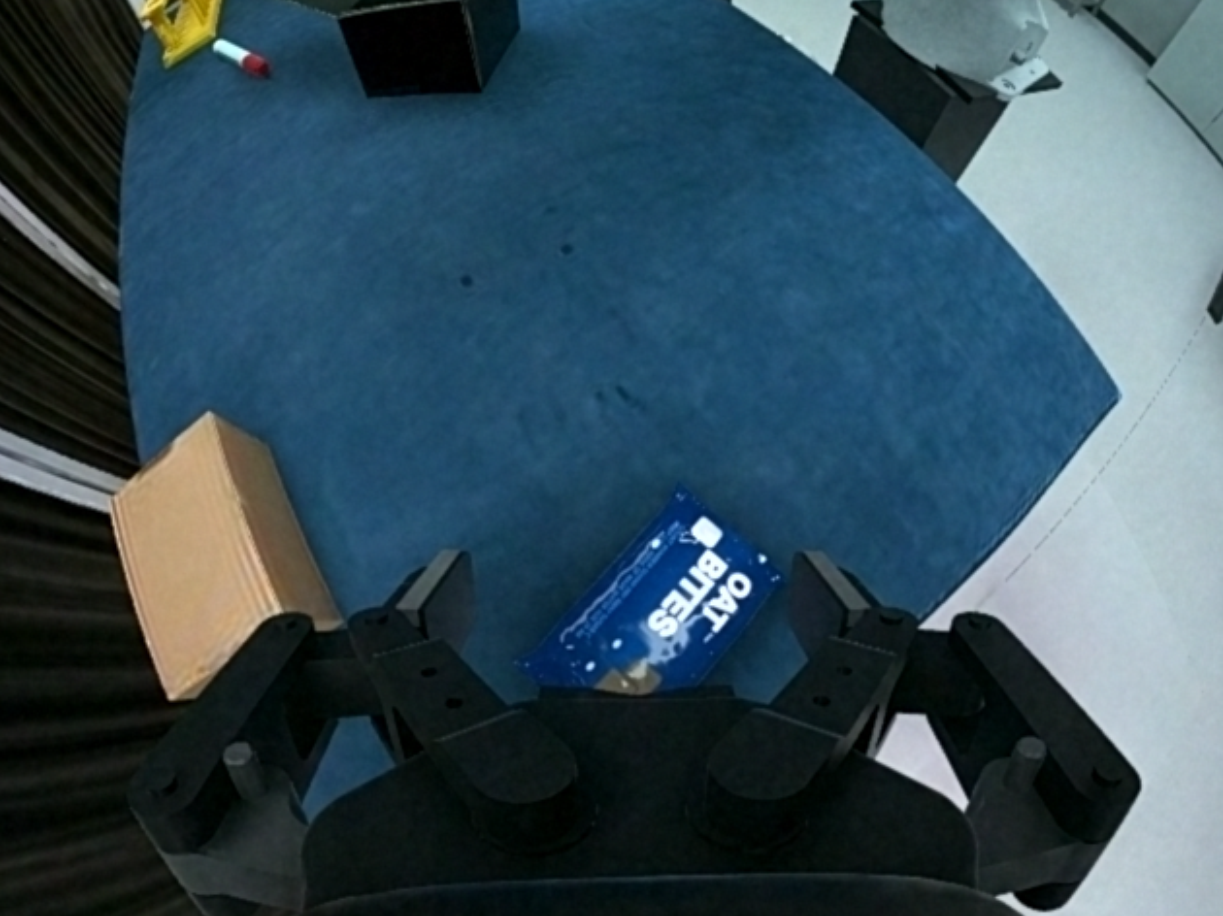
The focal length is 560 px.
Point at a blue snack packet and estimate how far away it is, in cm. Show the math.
Location: (678, 571)
Edge pixels: (601, 576), (707, 673)
Size in pixels = sqrt((707 - 601)^2 + (673 - 576)^2) = 144 px
Real size ≈ 6.3 cm
Depth = focal length * real size / size in pixels = 560 * 6.3 / 144 = 24.5 cm
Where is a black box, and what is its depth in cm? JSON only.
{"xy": [428, 43], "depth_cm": 30.5}
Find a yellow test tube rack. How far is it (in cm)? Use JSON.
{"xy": [208, 0], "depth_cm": 42.7}
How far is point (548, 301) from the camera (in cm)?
30.3
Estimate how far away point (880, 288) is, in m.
0.315
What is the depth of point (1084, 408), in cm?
29.8
